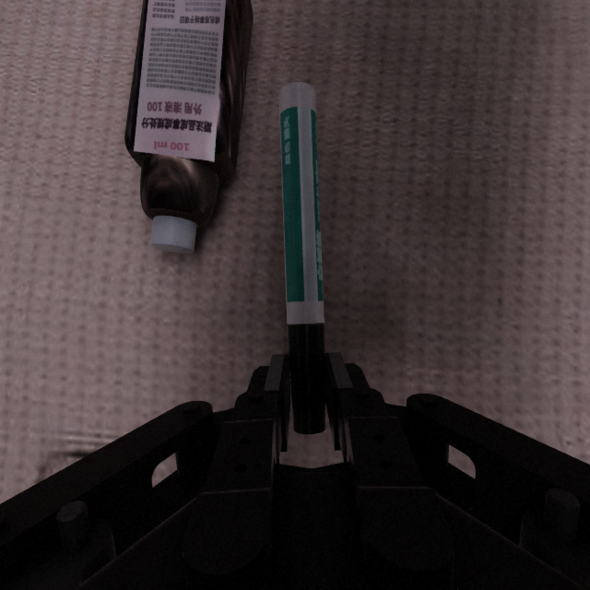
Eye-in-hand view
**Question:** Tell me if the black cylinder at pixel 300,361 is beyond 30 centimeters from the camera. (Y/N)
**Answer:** N.

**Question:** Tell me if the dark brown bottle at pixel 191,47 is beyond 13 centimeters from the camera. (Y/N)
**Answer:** Y.

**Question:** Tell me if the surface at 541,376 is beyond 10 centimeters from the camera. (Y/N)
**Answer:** Y.

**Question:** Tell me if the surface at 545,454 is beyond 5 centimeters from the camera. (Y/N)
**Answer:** Y.

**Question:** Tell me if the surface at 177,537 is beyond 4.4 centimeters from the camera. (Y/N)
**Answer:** Y.

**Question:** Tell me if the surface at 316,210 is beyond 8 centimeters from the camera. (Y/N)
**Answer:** Y.

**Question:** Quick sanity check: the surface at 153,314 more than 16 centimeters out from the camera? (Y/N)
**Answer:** Y.

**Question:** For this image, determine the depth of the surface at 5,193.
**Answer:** 23.1 centimeters from the camera.

